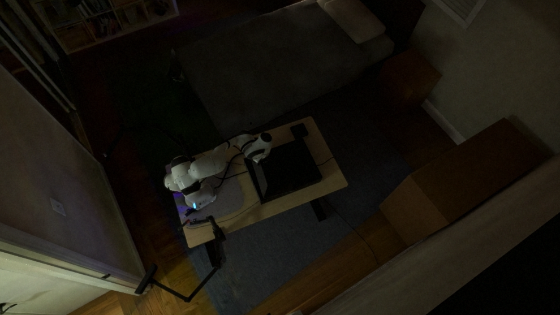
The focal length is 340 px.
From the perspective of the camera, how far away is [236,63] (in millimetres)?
3394

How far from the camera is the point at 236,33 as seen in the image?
3578mm

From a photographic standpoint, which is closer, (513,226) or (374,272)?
(513,226)

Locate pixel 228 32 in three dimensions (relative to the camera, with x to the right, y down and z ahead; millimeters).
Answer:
(-553, -1331, 3559)

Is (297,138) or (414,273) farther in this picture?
(297,138)

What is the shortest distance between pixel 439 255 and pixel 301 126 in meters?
1.510

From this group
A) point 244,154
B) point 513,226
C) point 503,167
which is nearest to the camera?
point 513,226

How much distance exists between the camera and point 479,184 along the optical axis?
2.607 m

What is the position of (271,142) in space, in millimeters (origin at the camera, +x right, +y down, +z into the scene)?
(-51, -83, 1896)

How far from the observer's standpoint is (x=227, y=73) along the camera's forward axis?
10.889 ft

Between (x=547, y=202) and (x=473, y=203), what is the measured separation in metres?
1.682

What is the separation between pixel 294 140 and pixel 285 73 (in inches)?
42.88

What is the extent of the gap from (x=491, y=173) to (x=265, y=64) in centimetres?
223.5

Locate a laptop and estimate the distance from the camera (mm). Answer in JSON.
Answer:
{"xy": [268, 172], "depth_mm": 2394}

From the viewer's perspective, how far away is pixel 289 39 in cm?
357.4

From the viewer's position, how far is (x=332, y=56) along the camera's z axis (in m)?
3.493

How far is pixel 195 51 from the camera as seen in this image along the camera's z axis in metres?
3.428

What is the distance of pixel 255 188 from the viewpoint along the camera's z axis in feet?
7.785
